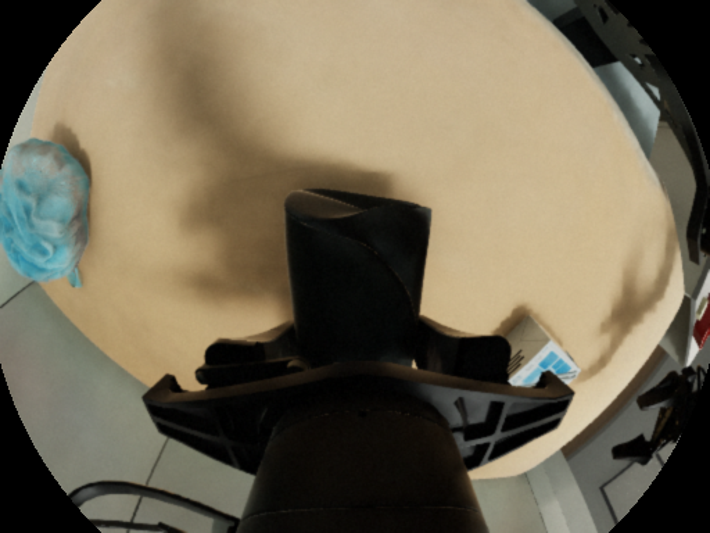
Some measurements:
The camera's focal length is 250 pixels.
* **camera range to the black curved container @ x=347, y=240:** 4 inches
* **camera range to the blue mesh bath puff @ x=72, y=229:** 5 inches
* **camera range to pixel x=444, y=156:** 6 inches
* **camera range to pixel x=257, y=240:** 7 inches
